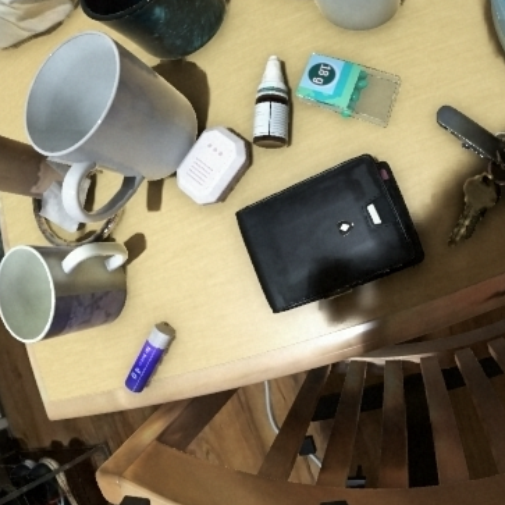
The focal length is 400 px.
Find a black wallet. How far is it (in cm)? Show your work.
Location: (340, 228)
Edges: (252, 263), (406, 204)
Size in pixels = sqrt((406 - 252)^2 + (263 - 204)^2) = 165 px
Real size ≈ 11.8 cm
Depth = focal length * real size / size in pixels = 400 * 11.8 / 165 = 28.6 cm
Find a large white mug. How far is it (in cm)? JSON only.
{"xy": [89, 92], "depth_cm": 29.0}
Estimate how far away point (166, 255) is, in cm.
34.1
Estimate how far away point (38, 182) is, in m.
0.306
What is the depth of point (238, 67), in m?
0.322
